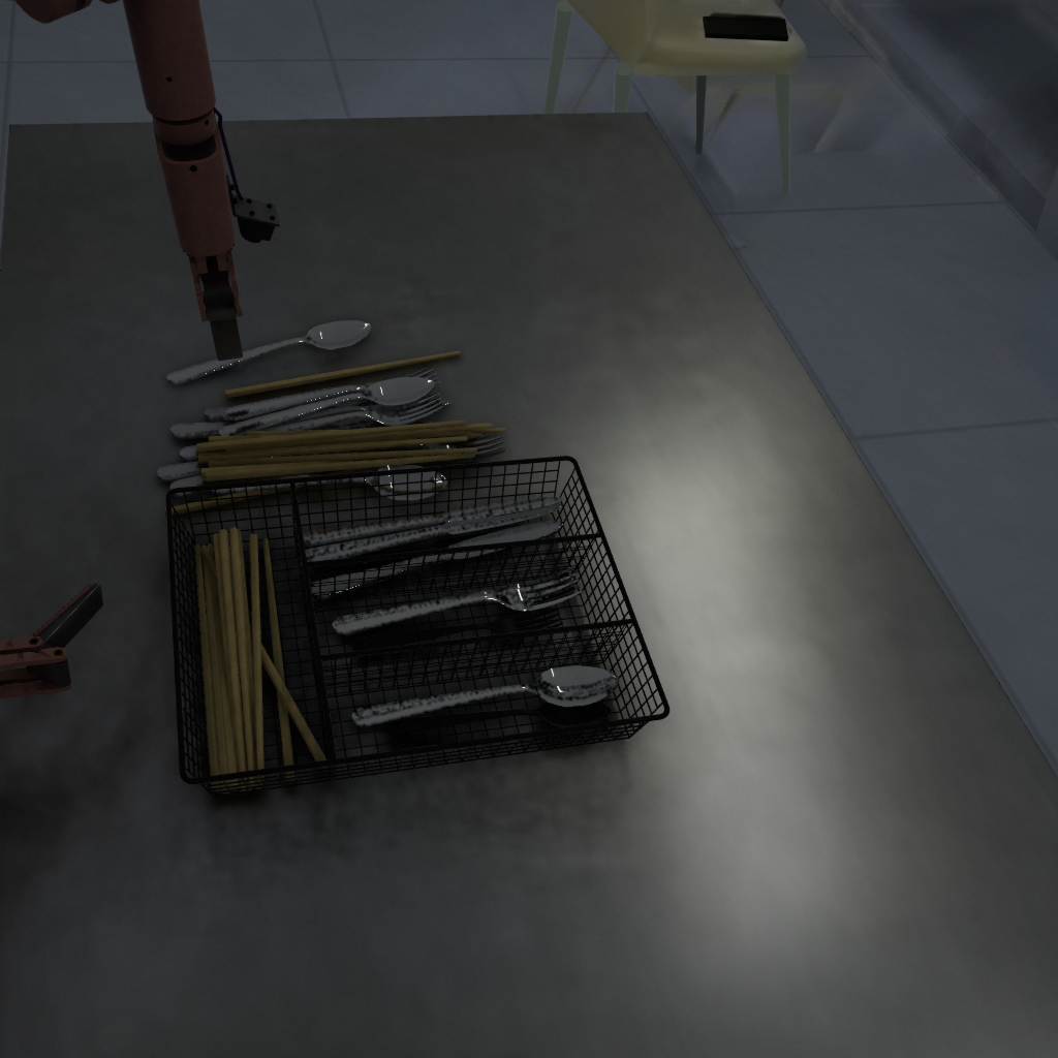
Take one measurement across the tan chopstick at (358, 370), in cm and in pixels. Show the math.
True span ≈ 22.2 cm
Edges: (224, 394), (460, 353)
Apparent span = √((460 − 224)² + (394 − 353)²) = 240 px
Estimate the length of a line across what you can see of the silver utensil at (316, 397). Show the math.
True span ≈ 12.5 cm
Edges: (227, 415), (368, 387)
Apparent span = √((368 − 227)² + (415 − 387)²) = 144 px
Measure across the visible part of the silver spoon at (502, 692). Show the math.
True span ≈ 17.8 cm
Edges: (374, 704), (618, 682)
Apparent span = √((618 − 374)² + (704 − 682)²) = 245 px
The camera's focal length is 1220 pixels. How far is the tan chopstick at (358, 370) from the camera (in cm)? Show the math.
Depth = focal length × true span ÷ apparent span = 1220 × 22.2 ÷ 240 = 112.8 cm
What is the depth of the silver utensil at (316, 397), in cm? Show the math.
Depth = focal length × true span ÷ apparent span = 1220 × 12.5 ÷ 144 = 105.9 cm
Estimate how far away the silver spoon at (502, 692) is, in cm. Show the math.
Depth = focal length × true span ÷ apparent span = 1220 × 17.8 ÷ 245 = 88.6 cm
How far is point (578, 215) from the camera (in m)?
1.344
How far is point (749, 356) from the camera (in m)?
1.201
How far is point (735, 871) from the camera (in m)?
0.805
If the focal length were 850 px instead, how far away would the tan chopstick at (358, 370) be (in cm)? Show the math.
Depth = focal length × true span ÷ apparent span = 850 × 22.2 ÷ 240 = 78.6 cm
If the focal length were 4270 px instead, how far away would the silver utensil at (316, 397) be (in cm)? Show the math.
Depth = focal length × true span ÷ apparent span = 4270 × 12.5 ÷ 144 = 370.7 cm
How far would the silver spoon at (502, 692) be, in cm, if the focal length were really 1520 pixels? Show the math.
Depth = focal length × true span ÷ apparent span = 1520 × 17.8 ÷ 245 = 110.4 cm
